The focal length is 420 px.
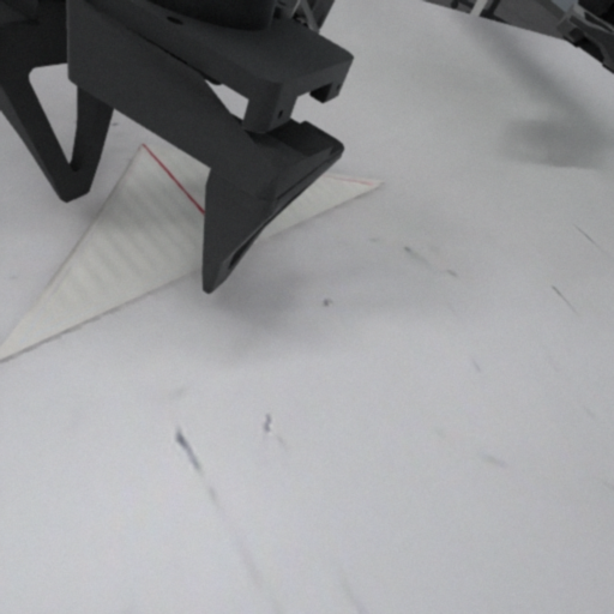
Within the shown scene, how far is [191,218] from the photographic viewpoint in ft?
0.72

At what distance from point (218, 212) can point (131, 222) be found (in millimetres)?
96

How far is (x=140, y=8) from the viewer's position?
0.10m

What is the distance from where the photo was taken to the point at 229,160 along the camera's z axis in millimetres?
115

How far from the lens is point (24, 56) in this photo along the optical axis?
0.14m

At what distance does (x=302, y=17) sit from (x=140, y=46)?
11.0 cm

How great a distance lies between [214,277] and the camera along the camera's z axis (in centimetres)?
16.9

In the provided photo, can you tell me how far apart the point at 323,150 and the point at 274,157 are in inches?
1.27

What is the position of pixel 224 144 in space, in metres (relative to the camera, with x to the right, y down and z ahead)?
(-0.022, -0.044, 0.114)

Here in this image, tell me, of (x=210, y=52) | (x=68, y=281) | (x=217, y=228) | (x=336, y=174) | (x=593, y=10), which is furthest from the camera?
(x=593, y=10)

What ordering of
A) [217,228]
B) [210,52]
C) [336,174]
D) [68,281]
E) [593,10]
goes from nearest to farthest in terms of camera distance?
[210,52] → [217,228] → [68,281] → [336,174] → [593,10]

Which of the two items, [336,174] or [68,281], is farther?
[336,174]

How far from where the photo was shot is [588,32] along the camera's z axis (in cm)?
29.7

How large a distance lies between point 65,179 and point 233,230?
0.329 ft

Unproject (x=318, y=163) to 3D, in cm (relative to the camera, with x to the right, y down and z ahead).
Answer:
(0.4, -4.7, 14.0)

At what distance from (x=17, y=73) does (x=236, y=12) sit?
0.268ft

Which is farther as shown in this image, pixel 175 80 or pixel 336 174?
pixel 336 174

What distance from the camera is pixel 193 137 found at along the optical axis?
116 millimetres

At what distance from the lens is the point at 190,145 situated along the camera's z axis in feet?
0.38

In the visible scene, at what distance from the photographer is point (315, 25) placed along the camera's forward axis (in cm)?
19.9

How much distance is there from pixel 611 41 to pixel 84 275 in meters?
0.39

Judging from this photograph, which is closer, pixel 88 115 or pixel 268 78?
pixel 268 78

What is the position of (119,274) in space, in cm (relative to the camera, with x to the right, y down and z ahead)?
(-8.2, -1.4, 18.6)
